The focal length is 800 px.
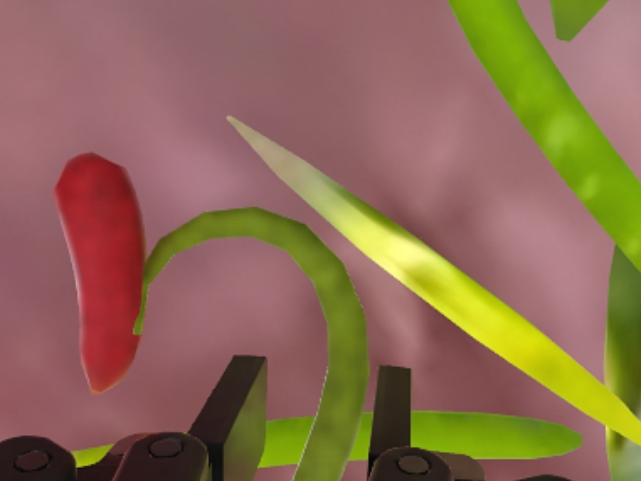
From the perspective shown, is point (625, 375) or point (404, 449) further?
point (625, 375)

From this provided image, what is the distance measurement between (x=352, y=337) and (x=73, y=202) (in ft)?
0.230

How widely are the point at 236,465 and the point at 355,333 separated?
5.4 cm

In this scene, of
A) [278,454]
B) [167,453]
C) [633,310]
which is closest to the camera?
[167,453]

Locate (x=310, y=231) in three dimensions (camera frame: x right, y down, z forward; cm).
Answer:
(-0.2, -0.2, 18.8)

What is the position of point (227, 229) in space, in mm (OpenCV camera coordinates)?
(-22, -3, 188)

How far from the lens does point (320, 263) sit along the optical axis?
0.186 m

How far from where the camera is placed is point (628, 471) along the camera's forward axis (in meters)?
0.190

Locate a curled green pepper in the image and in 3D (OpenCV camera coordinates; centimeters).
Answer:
(328, 446), at (0.2, 4.8, 18.8)

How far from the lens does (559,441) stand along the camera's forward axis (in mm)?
192

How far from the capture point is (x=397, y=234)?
182 mm

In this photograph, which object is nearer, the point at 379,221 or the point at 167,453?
the point at 167,453

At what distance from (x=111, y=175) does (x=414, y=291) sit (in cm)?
7.5

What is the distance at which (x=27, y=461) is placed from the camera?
11.6cm

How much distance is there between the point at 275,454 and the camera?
0.659 ft

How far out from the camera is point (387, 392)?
5.84 inches

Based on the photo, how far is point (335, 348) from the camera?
0.615ft

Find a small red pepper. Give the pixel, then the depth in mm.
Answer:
[101,286], 186 mm

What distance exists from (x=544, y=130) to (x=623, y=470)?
0.088 meters
